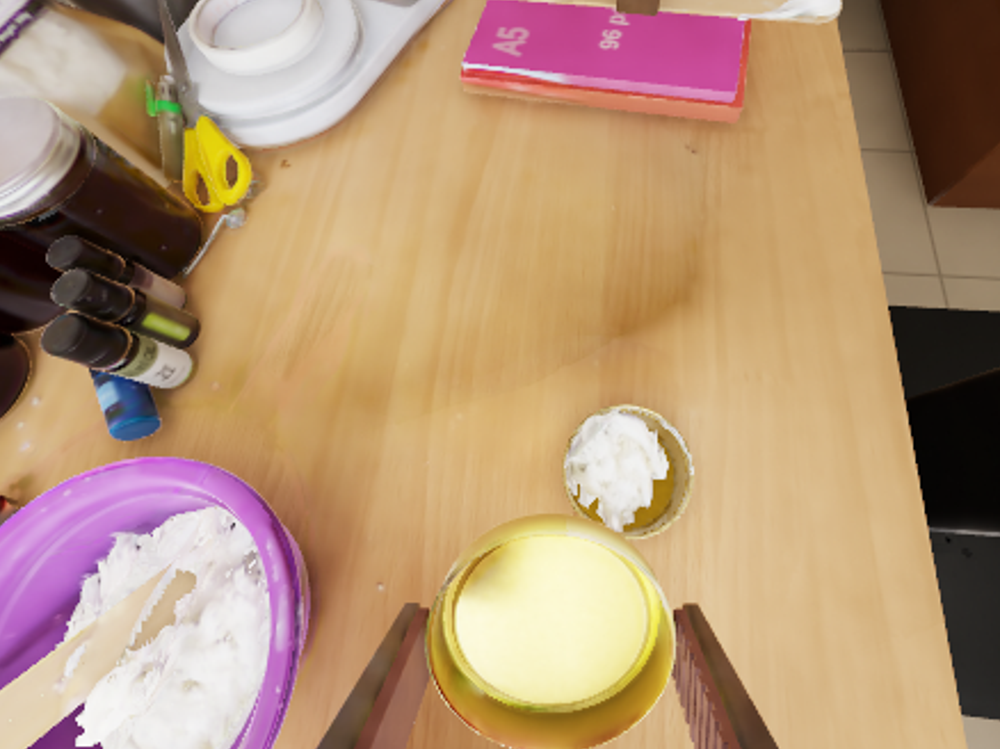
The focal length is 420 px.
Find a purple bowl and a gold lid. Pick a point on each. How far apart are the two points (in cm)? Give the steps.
Purple bowl: at (33, 606), depth ≈ 19.3 cm
Gold lid: at (501, 651), depth ≈ 12.0 cm
Difference in the image plane ≈ 22.6 cm
Depth difference = 19.3 − 12.0 = 7.3 cm
Total distance = √(difference in the image plane² + depth difference²) = √(22.6² + 7.3²) = 23.7 cm
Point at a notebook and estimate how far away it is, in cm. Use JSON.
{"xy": [546, 90], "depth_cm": 32.2}
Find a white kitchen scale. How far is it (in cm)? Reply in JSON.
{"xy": [268, 113], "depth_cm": 30.7}
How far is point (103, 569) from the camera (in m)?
0.206
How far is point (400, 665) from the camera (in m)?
0.096
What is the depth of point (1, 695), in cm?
17.1
